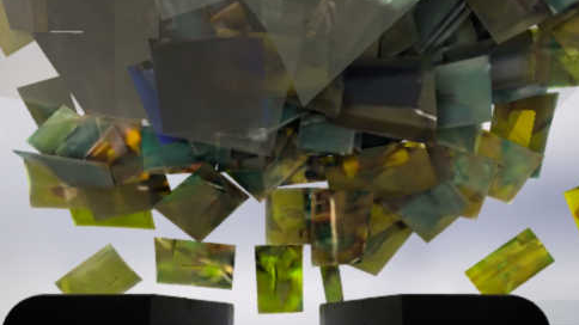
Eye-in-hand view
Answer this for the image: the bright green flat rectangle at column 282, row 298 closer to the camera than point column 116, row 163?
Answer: nope
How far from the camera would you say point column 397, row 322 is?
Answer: 64 mm
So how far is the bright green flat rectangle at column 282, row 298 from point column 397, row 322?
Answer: 122 mm
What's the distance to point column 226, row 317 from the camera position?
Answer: 111 mm
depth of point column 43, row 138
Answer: 146 mm
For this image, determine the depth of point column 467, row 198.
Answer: 147 mm
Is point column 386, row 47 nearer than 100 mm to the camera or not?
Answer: nope
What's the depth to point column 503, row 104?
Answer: 148 mm
